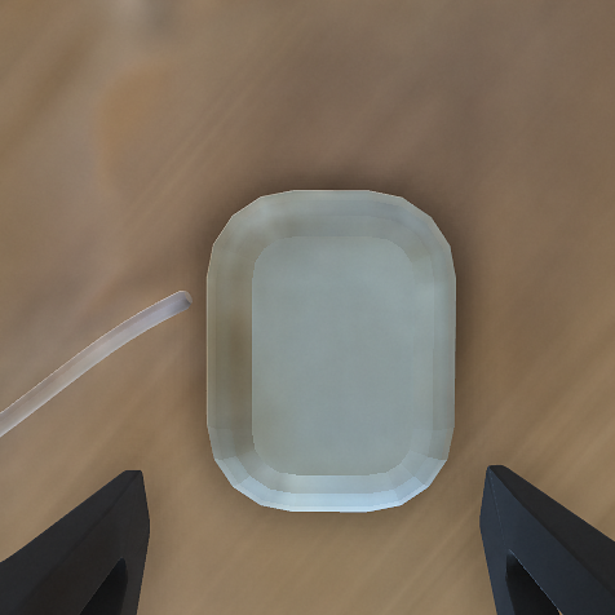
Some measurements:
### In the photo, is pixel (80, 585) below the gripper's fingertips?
Yes.

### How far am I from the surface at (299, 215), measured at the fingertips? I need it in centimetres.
About 5.0 cm straight-line.

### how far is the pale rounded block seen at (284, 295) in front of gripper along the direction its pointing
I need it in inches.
0.4 in or so.

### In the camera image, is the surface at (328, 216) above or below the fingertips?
In the camera image, the surface at (328, 216) is above the fingertips.

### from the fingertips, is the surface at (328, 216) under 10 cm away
yes

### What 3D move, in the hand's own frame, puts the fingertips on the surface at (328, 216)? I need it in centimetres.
It's 0.2 cm to the right, 4.7 cm up and 1.5 cm forward.

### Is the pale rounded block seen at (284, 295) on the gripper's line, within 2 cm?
no

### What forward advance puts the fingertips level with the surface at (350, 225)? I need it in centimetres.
Roughly 1.4 cm ahead of the tips.

